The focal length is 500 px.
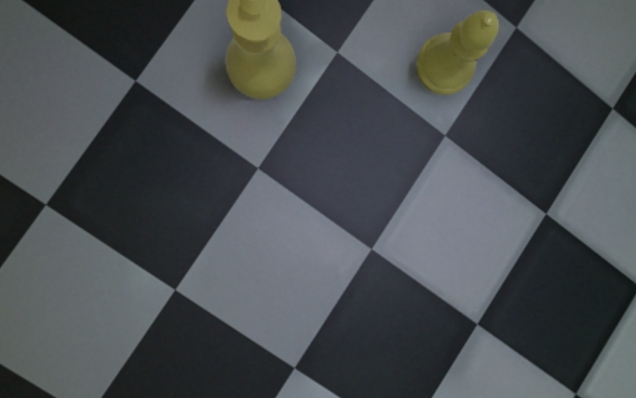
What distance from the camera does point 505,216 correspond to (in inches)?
5.41

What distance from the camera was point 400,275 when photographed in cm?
13.4

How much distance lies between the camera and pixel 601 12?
5.58 inches

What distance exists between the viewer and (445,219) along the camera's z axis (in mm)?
136

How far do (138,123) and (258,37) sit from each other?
47 millimetres

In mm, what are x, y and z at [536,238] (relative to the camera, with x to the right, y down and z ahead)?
(61, 11, 138)

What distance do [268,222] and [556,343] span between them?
88 millimetres

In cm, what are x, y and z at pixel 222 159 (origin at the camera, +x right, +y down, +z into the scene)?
(-2.4, -1.0, 12.9)

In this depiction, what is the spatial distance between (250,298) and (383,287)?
0.115ft

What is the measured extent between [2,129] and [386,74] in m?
0.095

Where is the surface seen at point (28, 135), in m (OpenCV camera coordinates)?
(-0.069, -0.015, 0.124)

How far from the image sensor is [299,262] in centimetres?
13.1

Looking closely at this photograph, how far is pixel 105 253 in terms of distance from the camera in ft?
0.412

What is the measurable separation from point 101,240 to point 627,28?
15.5 centimetres

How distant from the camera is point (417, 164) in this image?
135mm

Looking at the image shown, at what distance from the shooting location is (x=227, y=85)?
0.130 metres

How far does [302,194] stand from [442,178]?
3.8cm

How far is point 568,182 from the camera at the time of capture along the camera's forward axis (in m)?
0.140
